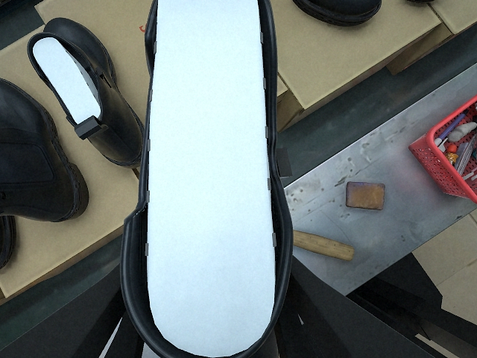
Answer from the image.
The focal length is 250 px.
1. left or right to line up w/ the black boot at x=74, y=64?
left
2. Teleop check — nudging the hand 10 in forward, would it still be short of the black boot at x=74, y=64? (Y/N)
N
